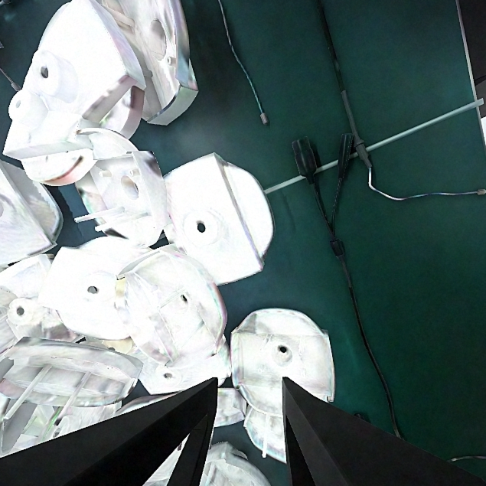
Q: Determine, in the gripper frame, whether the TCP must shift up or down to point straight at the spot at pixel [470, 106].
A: In gripper coordinates, pointing straight at the spot at pixel [470, 106] requires the gripper to move up.
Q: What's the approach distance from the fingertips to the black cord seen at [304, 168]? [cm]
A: 6 centimetres from the fingertips.
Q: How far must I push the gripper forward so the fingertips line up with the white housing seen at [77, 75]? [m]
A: The white housing seen at [77, 75] is 0.03 metres ahead.
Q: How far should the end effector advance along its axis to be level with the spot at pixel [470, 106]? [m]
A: 0.04 metres from the fingertips.
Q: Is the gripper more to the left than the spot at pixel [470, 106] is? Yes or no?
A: Yes.
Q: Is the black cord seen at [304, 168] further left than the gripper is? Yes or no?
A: No.
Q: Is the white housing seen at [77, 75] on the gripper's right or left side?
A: Left for the white housing seen at [77, 75].
